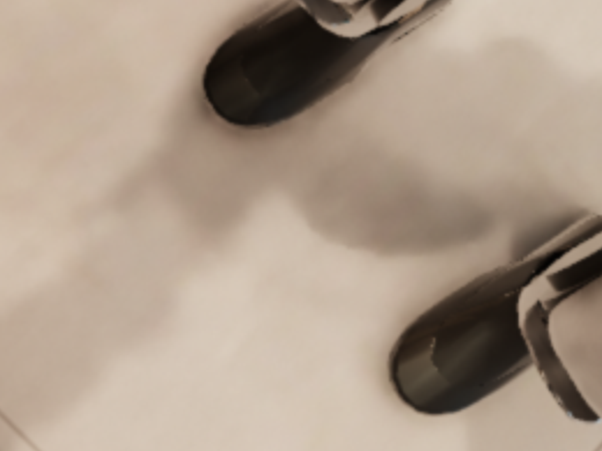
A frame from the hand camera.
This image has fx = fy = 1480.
<question>Could you estimate how far the point at (x=12, y=230) is from the camera?</question>
<answer>approximately 100.5 centimetres</answer>
<question>Is the point at (x=364, y=283) in excess of 50 centimetres from the lens? Yes or no?</question>
<answer>yes</answer>
<question>What depth would a depth sensor at the camera report for the point at (x=239, y=91)?</question>
<answer>approximately 101.9 centimetres</answer>
<question>The point at (x=137, y=338) — depth?</question>
<answer>approximately 101.3 centimetres</answer>
<question>Work out how far the point at (x=209, y=165) is from the camera's viewpoint.</question>
<answer>approximately 103.5 centimetres</answer>
<question>Can you tell how far the point at (x=79, y=276) is from the camera?</question>
<answer>approximately 101.0 centimetres</answer>
